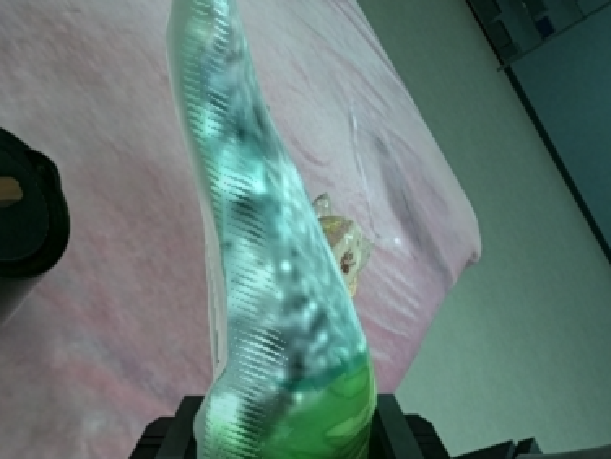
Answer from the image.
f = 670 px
Which of these two is further from the camera: the point at (30, 244), the point at (210, 67)?
[a] the point at (210, 67)
[b] the point at (30, 244)
Answer: [b] the point at (30, 244)
For the log: distance between the point at (8, 295) and the point at (210, 67)?
[a] 208 mm
[b] 111 mm
Answer: [a] 208 mm
what is distance between the point at (338, 370) and the point at (316, 340)
Answer: 7 mm
70 mm — is the point at (387, 441) closer than that to the camera?
[a] Yes
[b] No
Answer: [b] No
Say which is more distant from the camera: the point at (8, 295) or the point at (316, 340).
[a] the point at (316, 340)
[b] the point at (8, 295)
Answer: [b] the point at (8, 295)
Is the point at (221, 240) nearer than 240 mm to the camera or not?
[a] No
[b] Yes
Answer: [b] Yes
the depth at the point at (338, 370)?
[a] 70 mm
[b] 40 mm
[c] 123 mm
Answer: [c] 123 mm
